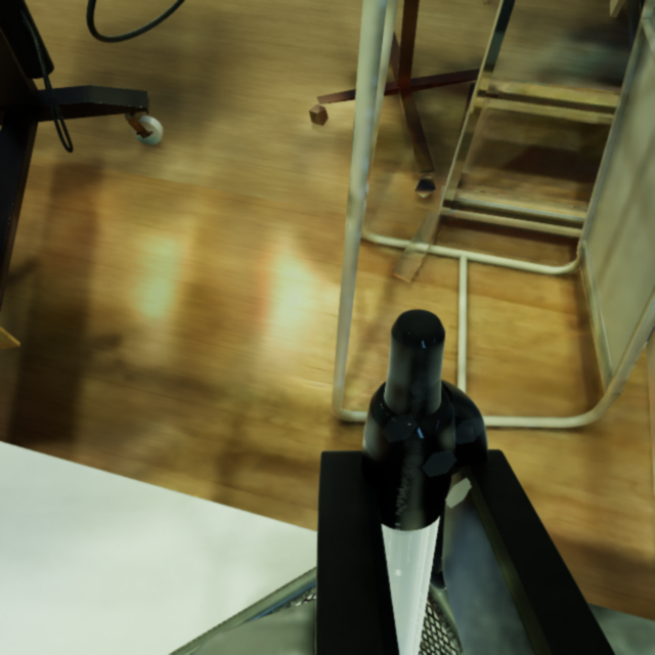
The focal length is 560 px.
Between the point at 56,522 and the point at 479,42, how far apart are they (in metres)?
1.91

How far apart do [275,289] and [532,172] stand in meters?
0.74

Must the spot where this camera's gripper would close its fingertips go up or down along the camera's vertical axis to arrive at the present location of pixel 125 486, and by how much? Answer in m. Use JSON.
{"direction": "down", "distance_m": 0.053}

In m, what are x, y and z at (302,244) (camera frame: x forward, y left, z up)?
(1.332, 0.060, 0.198)

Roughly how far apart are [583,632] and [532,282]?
4.257 feet

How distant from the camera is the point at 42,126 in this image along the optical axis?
1.58 m

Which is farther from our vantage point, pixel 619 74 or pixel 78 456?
pixel 619 74

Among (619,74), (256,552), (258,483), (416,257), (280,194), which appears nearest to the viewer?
(256,552)

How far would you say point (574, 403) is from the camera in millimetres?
1101

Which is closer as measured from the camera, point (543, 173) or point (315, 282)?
point (315, 282)

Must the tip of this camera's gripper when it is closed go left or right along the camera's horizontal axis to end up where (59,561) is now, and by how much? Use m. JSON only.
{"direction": "left", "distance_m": 0.138}

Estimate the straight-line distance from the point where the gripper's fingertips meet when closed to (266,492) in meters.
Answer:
0.98

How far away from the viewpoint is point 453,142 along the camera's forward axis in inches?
59.87

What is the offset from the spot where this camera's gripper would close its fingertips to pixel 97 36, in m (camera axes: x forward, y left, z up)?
(0.299, 0.167, 0.224)

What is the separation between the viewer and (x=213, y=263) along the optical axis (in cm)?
130.3

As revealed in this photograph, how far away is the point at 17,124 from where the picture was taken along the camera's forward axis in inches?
52.76

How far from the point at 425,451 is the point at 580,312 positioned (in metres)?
1.28

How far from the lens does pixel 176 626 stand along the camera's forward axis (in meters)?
0.25

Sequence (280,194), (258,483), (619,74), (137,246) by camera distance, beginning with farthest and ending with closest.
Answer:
1. (619,74)
2. (280,194)
3. (137,246)
4. (258,483)

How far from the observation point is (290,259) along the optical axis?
1.31 metres

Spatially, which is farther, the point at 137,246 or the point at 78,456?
the point at 137,246

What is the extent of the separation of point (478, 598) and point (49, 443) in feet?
3.81

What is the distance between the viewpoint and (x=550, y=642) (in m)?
0.05

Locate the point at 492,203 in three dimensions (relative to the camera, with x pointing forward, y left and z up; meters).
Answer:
(1.372, -0.405, 0.305)

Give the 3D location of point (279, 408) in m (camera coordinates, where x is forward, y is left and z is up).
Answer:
(1.103, 0.094, -0.160)

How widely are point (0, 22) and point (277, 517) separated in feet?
2.68

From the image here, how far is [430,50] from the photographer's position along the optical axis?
1.76 meters
